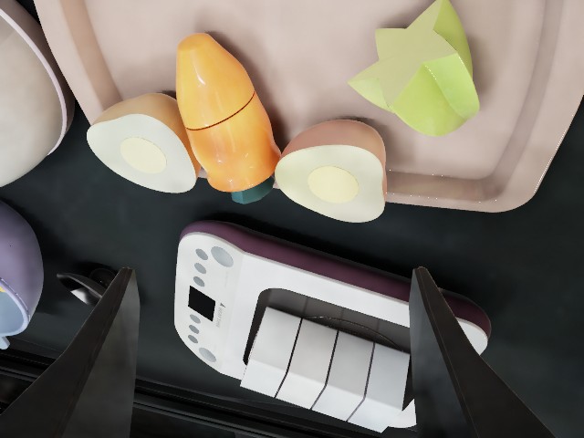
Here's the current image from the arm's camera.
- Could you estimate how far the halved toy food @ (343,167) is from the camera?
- 27.3 centimeters
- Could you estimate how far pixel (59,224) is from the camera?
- 42.4 centimeters
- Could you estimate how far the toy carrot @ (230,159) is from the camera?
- 27.6 centimeters
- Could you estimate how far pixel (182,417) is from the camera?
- 58.6 centimeters
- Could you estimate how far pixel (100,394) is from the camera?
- 12.5 centimeters
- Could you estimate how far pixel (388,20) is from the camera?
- 24.9 centimeters
